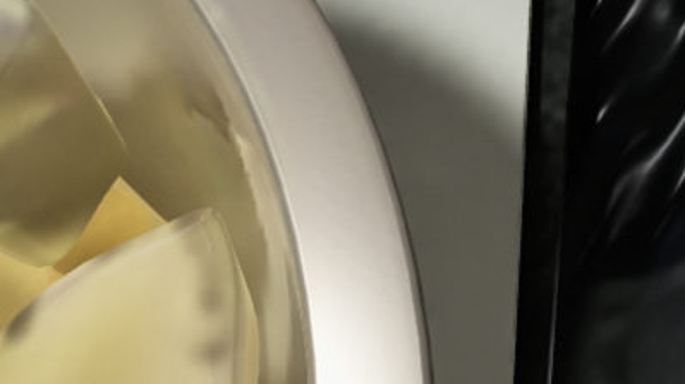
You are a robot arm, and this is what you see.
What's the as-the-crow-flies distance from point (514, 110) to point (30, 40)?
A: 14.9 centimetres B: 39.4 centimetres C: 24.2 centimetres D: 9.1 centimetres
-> A
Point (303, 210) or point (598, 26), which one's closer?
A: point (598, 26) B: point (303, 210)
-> B
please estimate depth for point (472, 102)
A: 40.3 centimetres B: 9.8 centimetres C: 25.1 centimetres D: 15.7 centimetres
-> C
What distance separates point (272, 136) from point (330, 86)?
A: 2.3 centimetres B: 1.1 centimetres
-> B
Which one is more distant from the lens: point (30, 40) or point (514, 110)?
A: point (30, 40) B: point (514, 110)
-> B
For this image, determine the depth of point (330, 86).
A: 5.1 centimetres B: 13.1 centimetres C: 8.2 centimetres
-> B
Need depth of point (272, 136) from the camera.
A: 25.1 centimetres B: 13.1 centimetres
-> B
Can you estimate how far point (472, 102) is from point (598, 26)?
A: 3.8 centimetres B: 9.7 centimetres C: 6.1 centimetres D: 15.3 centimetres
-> C
